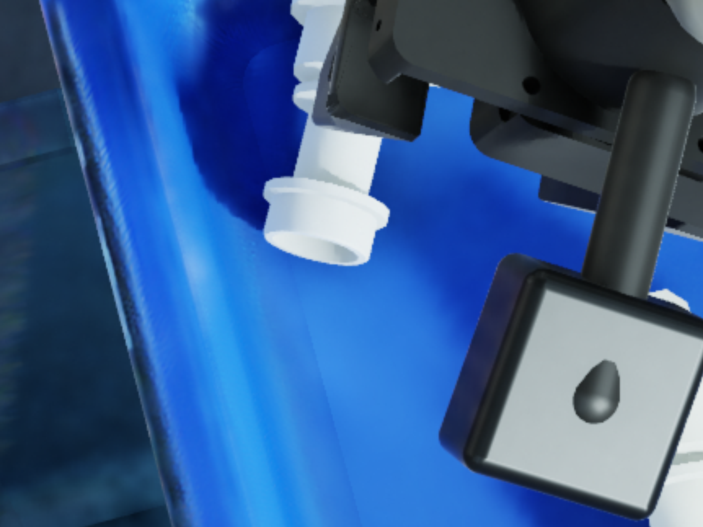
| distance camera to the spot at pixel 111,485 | 1059 millimeters |
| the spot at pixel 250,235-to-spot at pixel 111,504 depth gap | 207 millimeters |
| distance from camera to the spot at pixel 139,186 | 785 millimeters |
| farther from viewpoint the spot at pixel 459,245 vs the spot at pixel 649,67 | the spot at pixel 459,245 |
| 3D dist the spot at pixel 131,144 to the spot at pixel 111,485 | 287 millimeters |
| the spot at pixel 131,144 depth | 789 millimeters |
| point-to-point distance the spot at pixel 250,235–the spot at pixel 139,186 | 86 millimeters |
